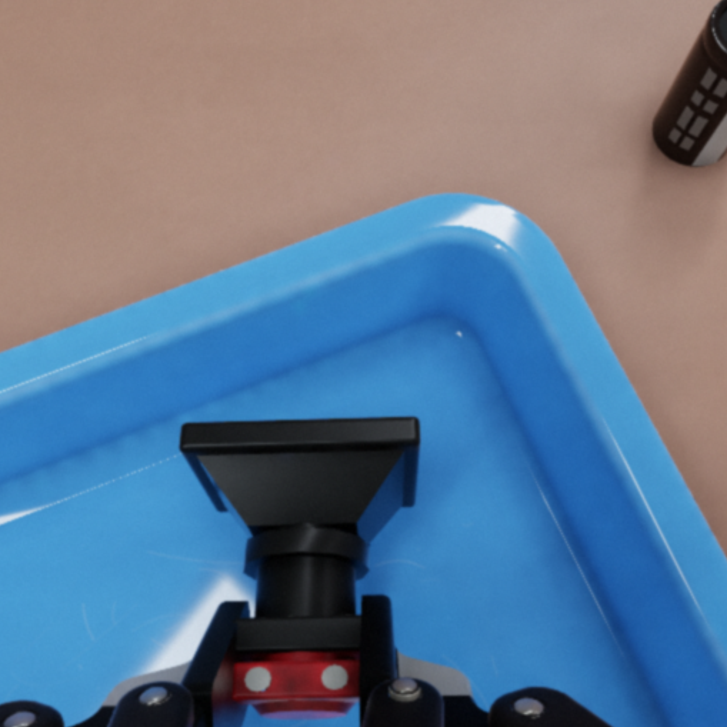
Q: Can you tell how far pixel (256, 207) is from the camera, in inches? Leave out the unit.
A: 9.6
Q: Which is nearer to the camera, would you say: pixel (442, 116) or pixel (466, 620)?
A: pixel (466, 620)
Q: From where this photo was taken, how far away is pixel (363, 329), in inches? Leave out the unit.
A: 8.6
